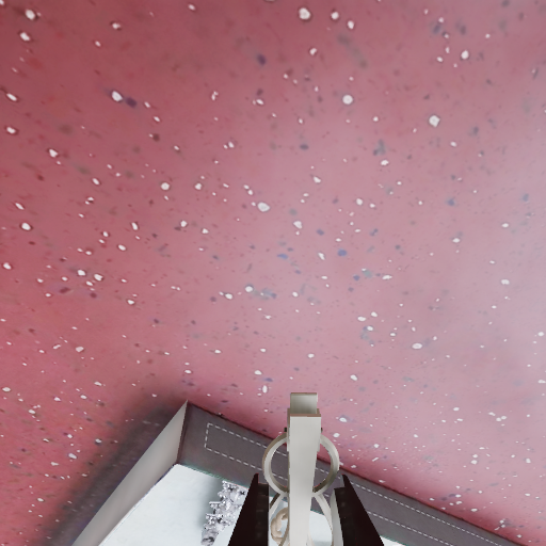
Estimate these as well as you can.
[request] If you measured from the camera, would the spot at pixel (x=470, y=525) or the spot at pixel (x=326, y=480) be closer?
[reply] spot at pixel (x=326, y=480)
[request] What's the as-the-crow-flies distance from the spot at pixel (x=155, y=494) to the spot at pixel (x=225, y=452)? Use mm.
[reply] 80
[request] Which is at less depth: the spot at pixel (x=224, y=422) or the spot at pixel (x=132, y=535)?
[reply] spot at pixel (x=224, y=422)
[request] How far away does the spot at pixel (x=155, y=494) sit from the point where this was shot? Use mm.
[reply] 290
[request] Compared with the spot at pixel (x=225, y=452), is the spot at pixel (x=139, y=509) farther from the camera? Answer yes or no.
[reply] yes
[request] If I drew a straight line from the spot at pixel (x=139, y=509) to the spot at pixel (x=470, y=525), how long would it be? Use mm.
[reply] 200
